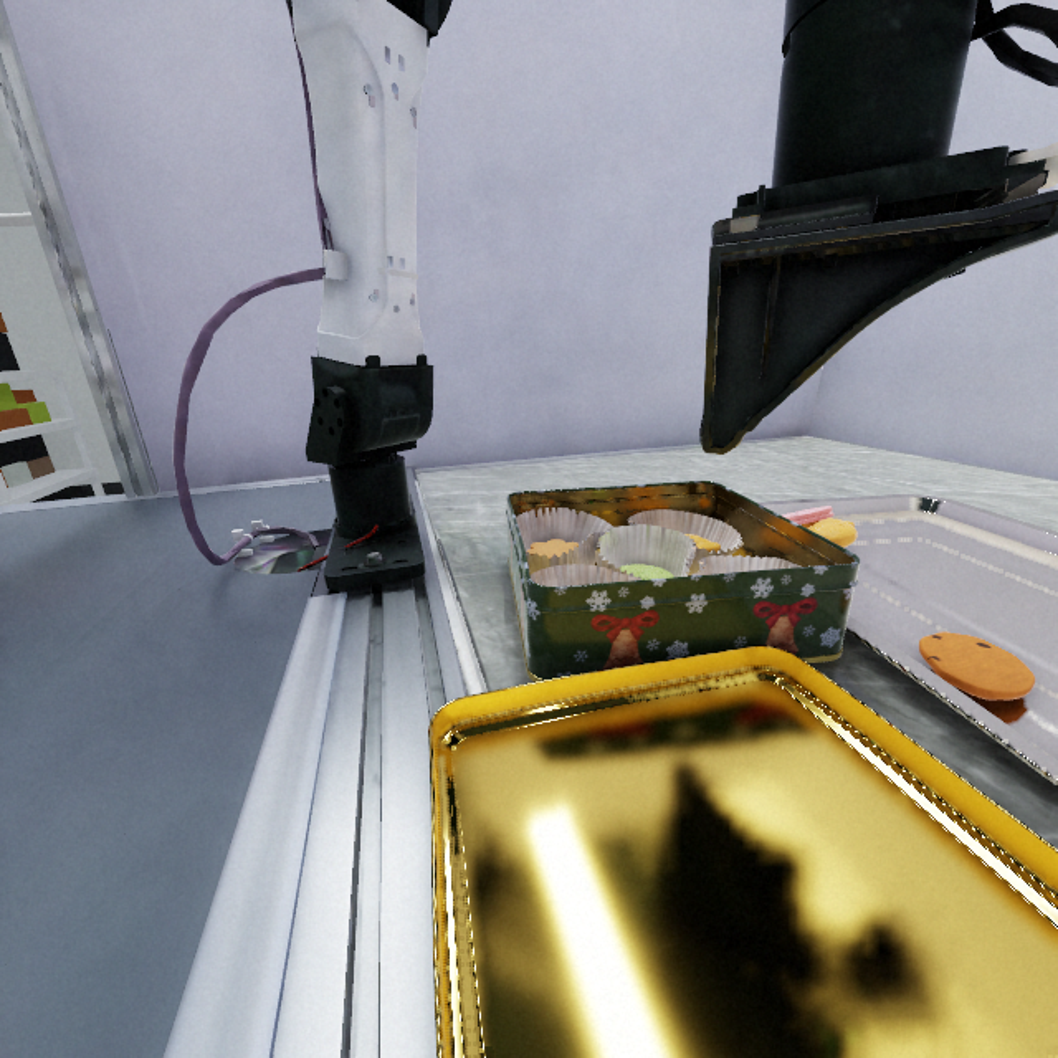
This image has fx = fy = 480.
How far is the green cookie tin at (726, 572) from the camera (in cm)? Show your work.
True size ≈ 17.1 cm
Opposite edges: (512, 587), (859, 563)
Size in pixels = √((859 - 512)² + (587 - 563)²) = 348 px
Depth = focal length × true size / size in pixels = 480 × 17.1 / 348 = 23.6 cm
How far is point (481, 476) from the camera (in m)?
0.654
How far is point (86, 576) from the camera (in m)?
0.381
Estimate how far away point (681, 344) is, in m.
0.757
